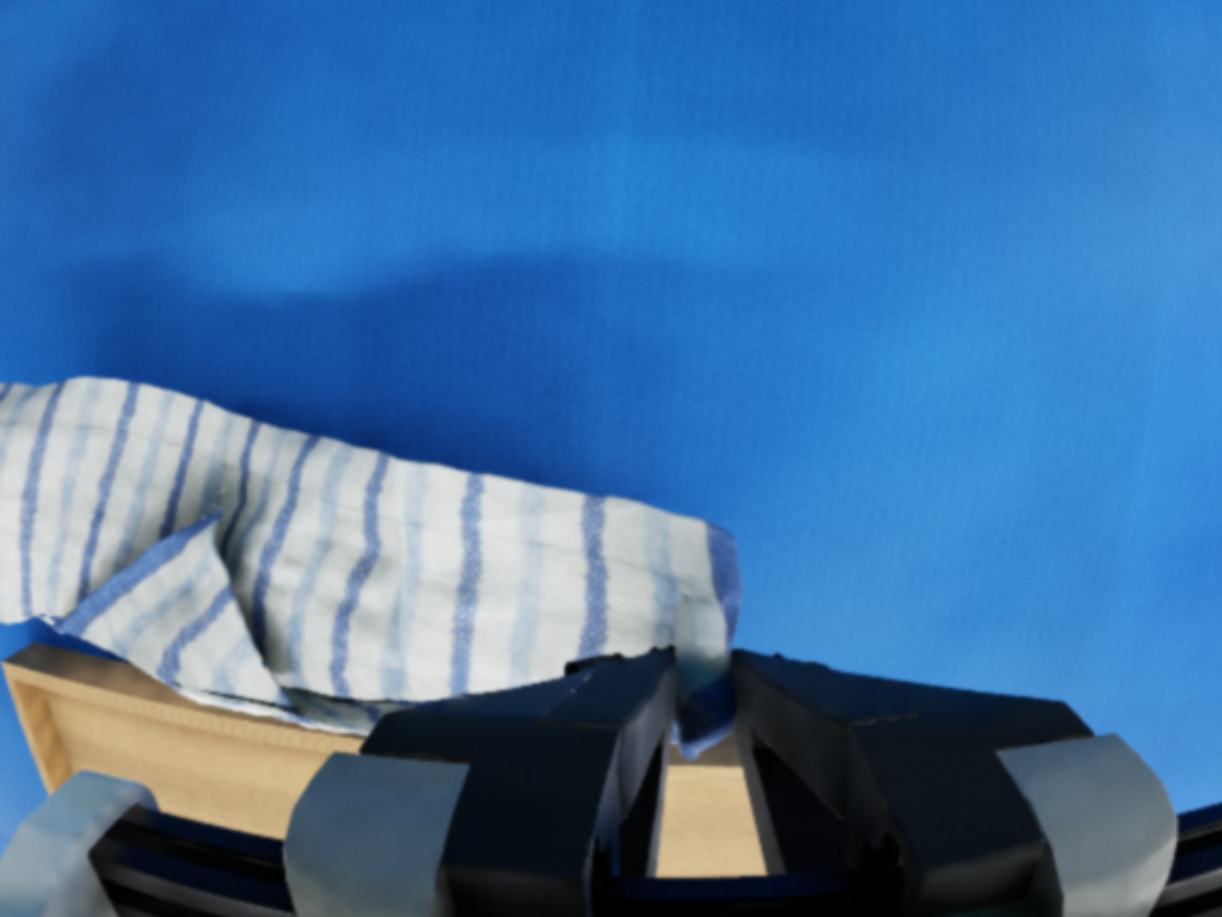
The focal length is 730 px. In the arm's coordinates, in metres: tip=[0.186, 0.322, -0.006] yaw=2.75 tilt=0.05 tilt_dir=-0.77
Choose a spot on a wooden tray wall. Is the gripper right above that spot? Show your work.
Wooden tray wall: pixel (20, 693)
Spot straight below the gripper: (705, 537)
Error right in the picture ≈ -0.318 m
Error up in the picture ≈ -0.084 m
Picture right, in the arm's axes = (cos(yaw), sin(yaw)) = (cos(2.75), sin(2.75)) = (-0.924, 0.382)
Picture up, in the arm's axes = (-sin(yaw), cos(yaw)) = (-0.382, -0.924)
Move = error right × picture right + error up × picture up = -0.318 × (-0.924, 0.382) + (-0.084) × (-0.382, -0.924) = (0.326, -0.044) m
Target = tip + move = (0.186, 0.322) + (0.326, -0.044) = (0.512, 0.278) m
Distance to move = √(0.326² + (-0.044)²) = 0.329 m
Lined up (within 0.02 m)? 0.329 ≥ 0.02, so no
